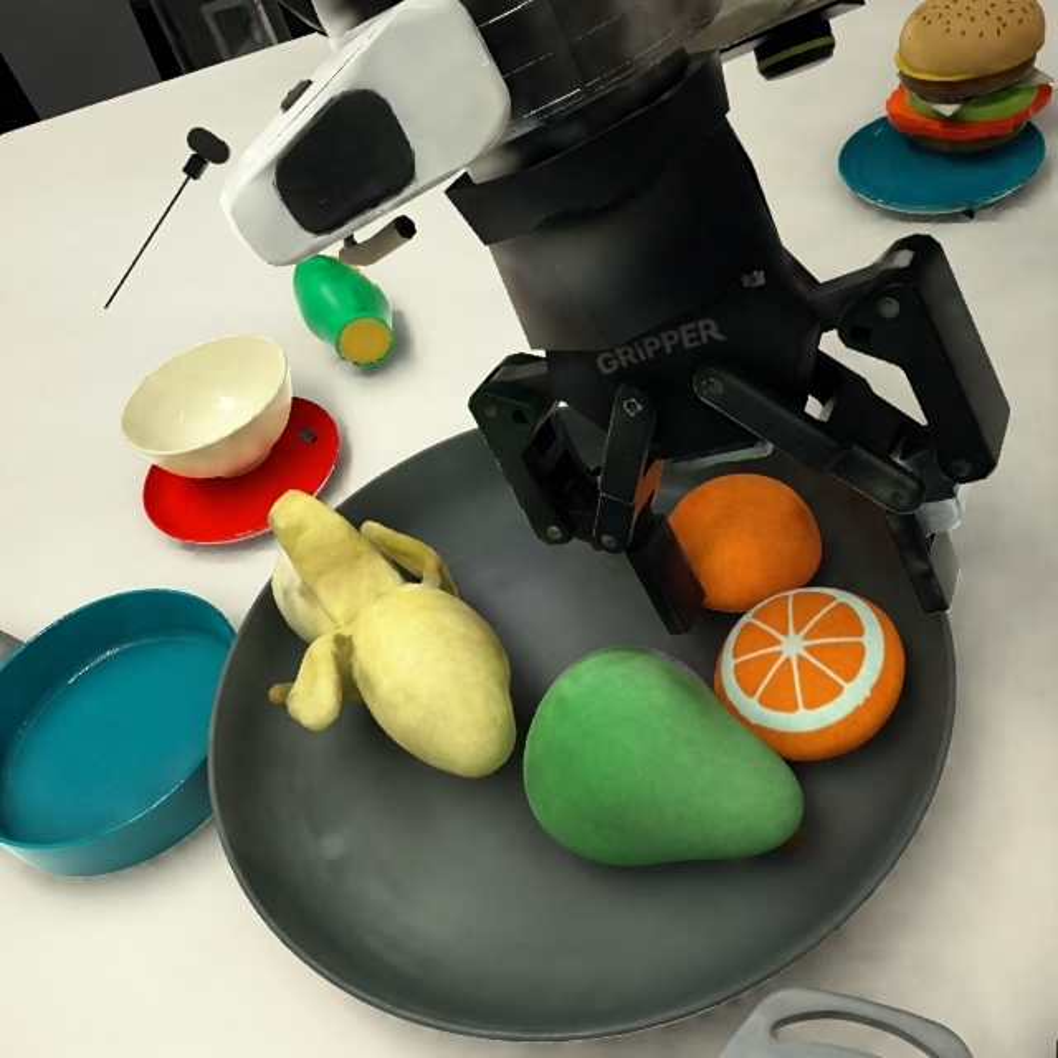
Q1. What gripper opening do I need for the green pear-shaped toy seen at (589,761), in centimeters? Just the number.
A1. 7.3

